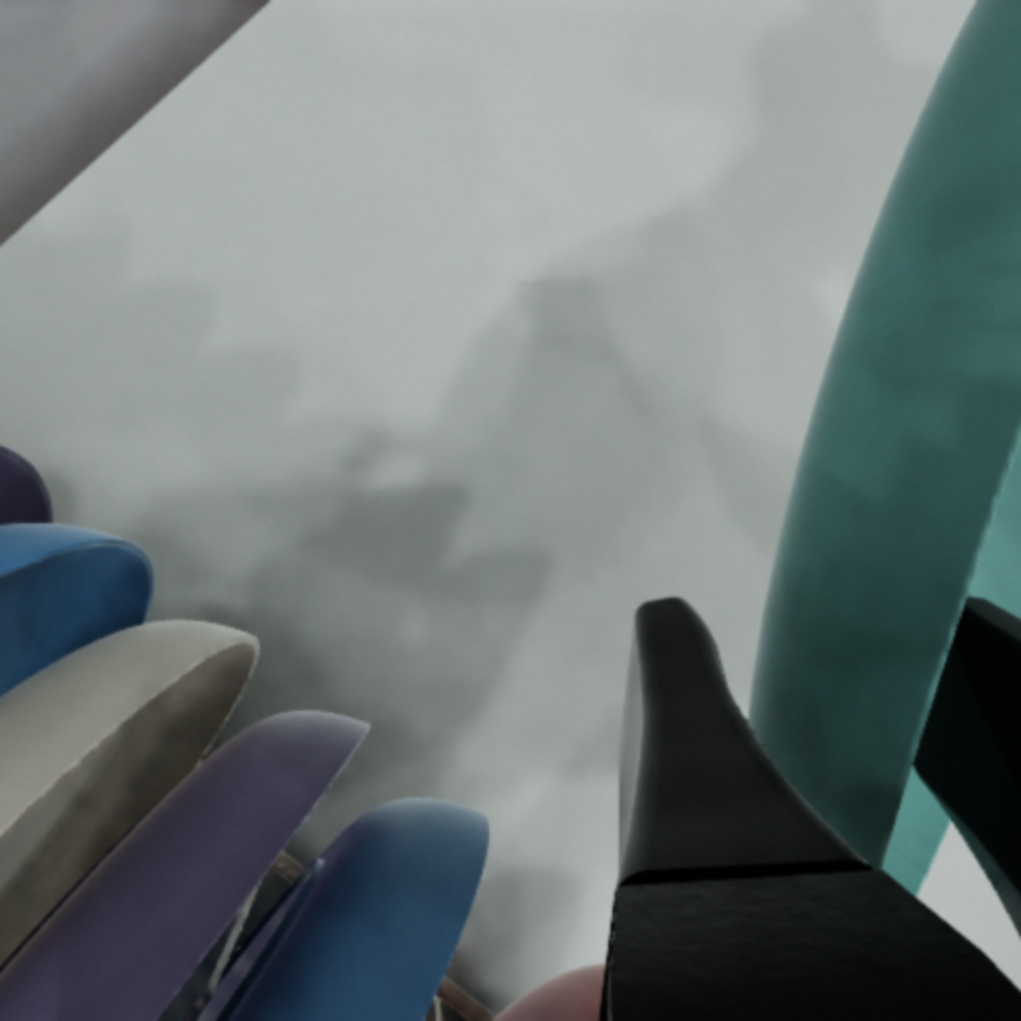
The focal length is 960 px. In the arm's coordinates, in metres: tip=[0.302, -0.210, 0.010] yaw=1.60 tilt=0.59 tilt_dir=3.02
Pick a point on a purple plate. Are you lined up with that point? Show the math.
Purple plate: pixel (98, 941)
Going straight down, the gripper lands at: (772, 657)
Offset right in the picture ~ -0.092 m
Offset up in the picture ~ -0.044 m
Picture right, in the arm's axes = (cos(yaw), sin(yaw)) = (cos(1.60), sin(1.60)) = (-0.029, 1.000)
Picture up, in the arm's axes = (-sin(yaw), cos(yaw)) = (-1.000, -0.029)
Move = offset right * picture right + offset up * picture up = -0.092 * (-0.029, 1.000) + (-0.044) * (-1.000, -0.029) = (0.047, -0.091) m
Target = tip + move = (0.302, -0.210) + (0.047, -0.091) = (0.349, -0.301) m
Distance to move = sqrt(0.047**2 + (-0.091)**2) = 0.102 m
Lined up (within 0.02 m)? 0.102 >= 0.02, so no
